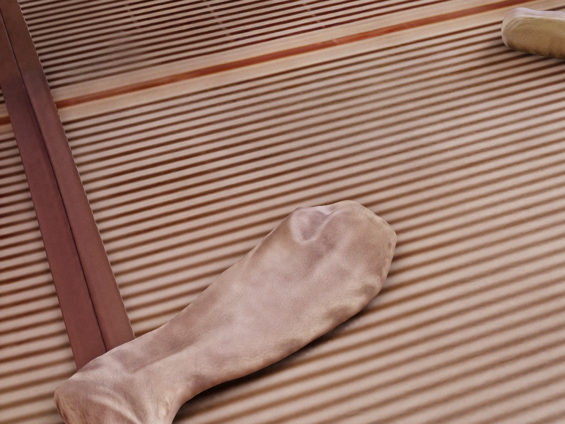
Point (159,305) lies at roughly 451 millimetres from the camera.
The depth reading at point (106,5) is 665 millimetres.
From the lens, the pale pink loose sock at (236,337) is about 418 millimetres away.
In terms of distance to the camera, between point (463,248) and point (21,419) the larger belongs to point (463,248).
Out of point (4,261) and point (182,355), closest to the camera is point (182,355).
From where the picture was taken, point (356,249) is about 457 millimetres away.
